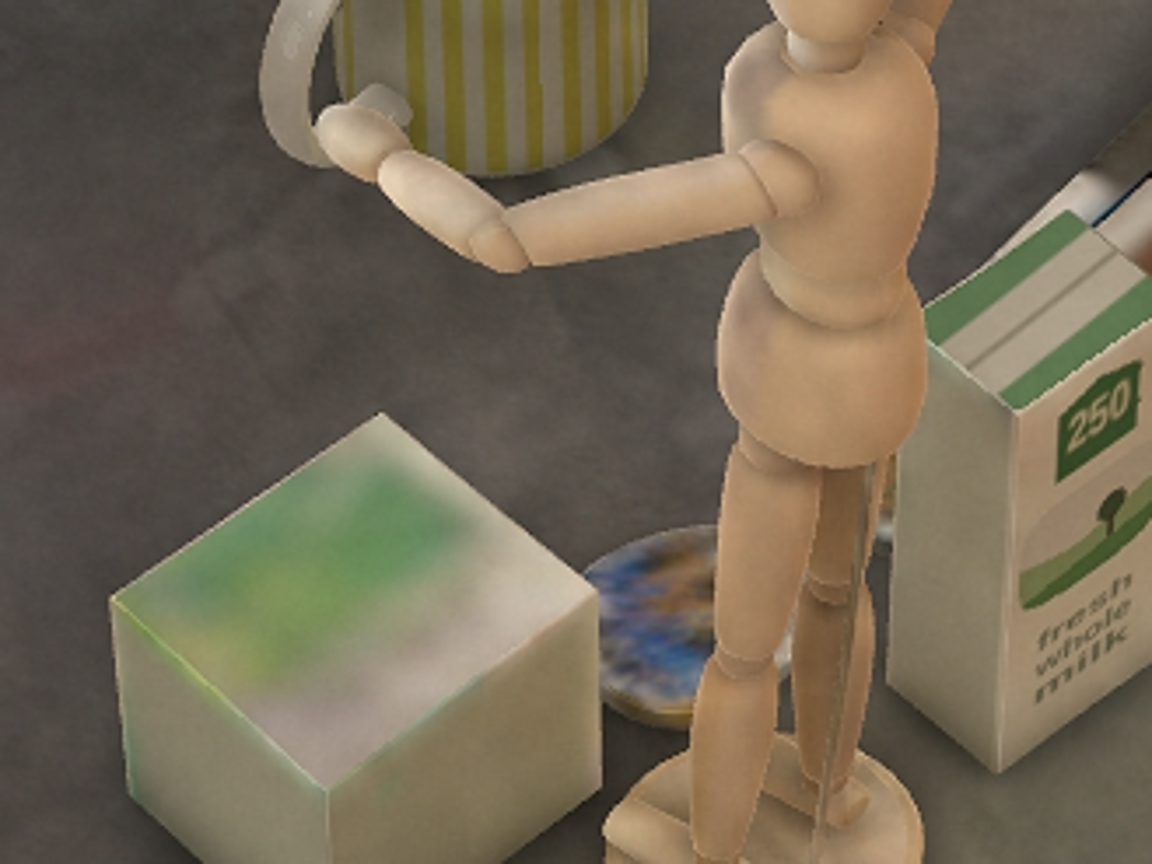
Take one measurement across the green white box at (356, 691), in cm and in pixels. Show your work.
Real size ≈ 11.2 cm
Endpoints: (170, 832), (546, 549)
Apparent size = √((546 − 170)² + (832 − 549)²) = 471 px
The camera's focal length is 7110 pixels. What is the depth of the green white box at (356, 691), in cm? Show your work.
Depth = focal length × real size ÷ apparent size = 7110 × 11.2 ÷ 471 = 169.1 cm
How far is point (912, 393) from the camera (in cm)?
147.7
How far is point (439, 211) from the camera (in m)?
1.431
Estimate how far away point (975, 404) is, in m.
1.572
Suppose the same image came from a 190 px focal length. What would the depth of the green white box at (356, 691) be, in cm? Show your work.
Depth = focal length × real size ÷ apparent size = 190 × 11.2 ÷ 471 = 4.5 cm
